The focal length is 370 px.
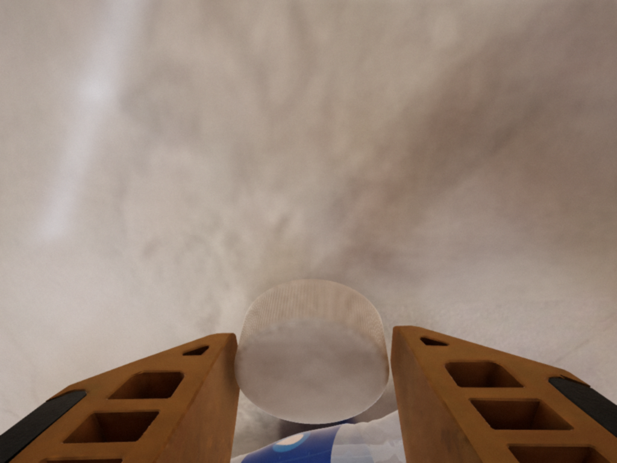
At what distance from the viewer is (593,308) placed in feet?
0.403

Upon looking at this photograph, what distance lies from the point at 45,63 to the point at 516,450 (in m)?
0.129

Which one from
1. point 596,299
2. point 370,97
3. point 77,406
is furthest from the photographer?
point 596,299

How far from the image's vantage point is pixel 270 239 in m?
0.118

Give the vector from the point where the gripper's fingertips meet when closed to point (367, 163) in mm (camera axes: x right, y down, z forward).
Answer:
(16, -50, 8)

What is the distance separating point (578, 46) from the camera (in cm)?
8.7

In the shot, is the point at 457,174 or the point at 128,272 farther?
the point at 128,272

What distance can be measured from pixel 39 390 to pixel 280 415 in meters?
0.136

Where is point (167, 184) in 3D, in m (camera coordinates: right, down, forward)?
(-0.042, -0.014, 0.111)

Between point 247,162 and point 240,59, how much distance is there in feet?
0.088

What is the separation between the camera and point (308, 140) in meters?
0.102

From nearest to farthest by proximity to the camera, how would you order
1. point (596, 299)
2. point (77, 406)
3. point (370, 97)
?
1. point (77, 406)
2. point (370, 97)
3. point (596, 299)

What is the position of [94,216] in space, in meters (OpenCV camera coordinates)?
(-0.068, -0.005, 0.118)

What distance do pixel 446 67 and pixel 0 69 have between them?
0.380 ft

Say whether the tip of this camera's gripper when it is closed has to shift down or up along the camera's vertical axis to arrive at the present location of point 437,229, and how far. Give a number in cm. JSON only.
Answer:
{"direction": "up", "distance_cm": 3.1}

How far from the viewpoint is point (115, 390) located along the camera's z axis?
65 mm

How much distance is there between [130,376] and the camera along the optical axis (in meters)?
0.070

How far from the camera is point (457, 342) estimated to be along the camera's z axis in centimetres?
7.8

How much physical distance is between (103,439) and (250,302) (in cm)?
7.2

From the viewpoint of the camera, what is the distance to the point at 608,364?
0.134 m

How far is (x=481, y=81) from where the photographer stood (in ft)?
0.302

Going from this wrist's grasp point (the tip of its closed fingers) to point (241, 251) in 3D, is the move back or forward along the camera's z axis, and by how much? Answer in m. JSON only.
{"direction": "forward", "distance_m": 0.025}

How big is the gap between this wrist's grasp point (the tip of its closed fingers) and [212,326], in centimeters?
5.6

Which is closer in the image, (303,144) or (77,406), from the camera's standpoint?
(77,406)

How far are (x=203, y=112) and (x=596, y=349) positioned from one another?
0.153 meters

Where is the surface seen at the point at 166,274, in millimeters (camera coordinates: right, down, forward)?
(-49, 15, 127)
